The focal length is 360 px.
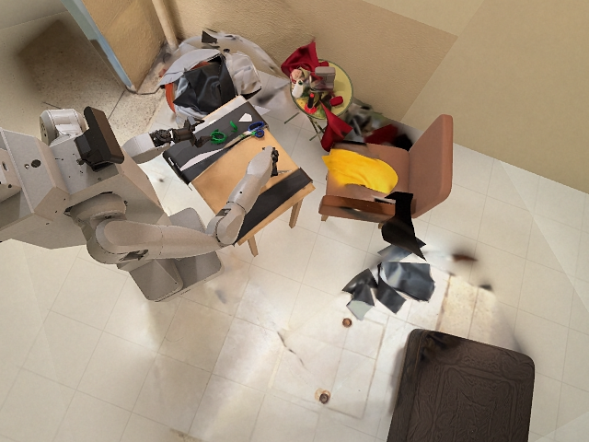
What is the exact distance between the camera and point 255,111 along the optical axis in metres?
1.922

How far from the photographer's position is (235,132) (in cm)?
188.0

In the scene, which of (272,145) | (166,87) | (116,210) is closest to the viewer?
(116,210)

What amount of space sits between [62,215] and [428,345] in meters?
2.104

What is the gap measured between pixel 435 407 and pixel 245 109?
207.7cm

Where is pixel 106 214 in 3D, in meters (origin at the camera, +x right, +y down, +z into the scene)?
(-0.573, -0.021, 1.082)

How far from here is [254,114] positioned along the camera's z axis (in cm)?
191.5

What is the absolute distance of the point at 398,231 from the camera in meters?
2.205

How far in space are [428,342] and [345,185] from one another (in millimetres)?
1124

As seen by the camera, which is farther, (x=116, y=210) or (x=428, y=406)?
(x=428, y=406)

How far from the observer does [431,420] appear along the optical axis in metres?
2.135

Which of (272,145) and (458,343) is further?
(458,343)

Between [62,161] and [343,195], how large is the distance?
5.178 feet

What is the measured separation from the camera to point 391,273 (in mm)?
2674

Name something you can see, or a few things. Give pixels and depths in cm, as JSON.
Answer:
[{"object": "scrap", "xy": [369, 289], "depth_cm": 262.7}, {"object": "long black fabric strip", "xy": [179, 151], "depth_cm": 183.4}, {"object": "dark red cloth", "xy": [337, 124], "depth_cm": 216.0}, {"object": "yellow cloth", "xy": [375, 177], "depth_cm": 230.1}]

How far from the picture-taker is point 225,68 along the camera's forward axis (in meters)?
2.262

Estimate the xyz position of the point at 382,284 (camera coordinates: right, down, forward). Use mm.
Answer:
(656, 478, 2654)

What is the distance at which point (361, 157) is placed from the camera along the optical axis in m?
2.330
